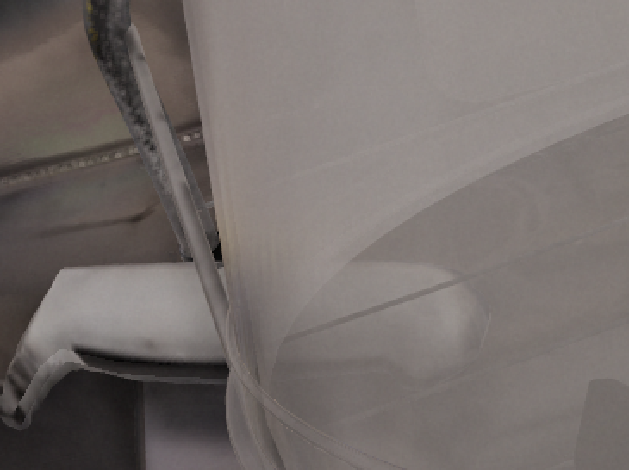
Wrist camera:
Find which of the white-handled knife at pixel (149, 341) and the spot at pixel (104, 212) is closer to the robot's fingertips.
Answer:
the white-handled knife
Figure out whether the spot at pixel (176, 259) lies left or right of the hand.
Answer:
left
Suppose you drive the end effector forward by 6 inches. Would you still come up short of the spot at pixel (176, 259)?
Answer:
yes
